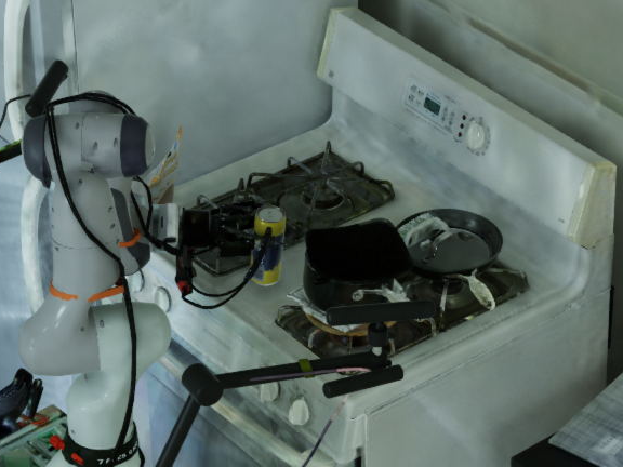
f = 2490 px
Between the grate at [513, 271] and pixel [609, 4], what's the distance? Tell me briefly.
Approximately 53 cm.
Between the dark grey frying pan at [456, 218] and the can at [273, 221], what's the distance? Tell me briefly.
Approximately 38 cm.
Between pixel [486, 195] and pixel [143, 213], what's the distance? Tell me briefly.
Approximately 71 cm.
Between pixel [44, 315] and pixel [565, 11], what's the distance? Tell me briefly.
Approximately 124 cm.
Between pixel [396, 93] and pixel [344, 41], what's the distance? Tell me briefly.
Approximately 18 cm.
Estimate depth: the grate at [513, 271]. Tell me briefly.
463 cm.
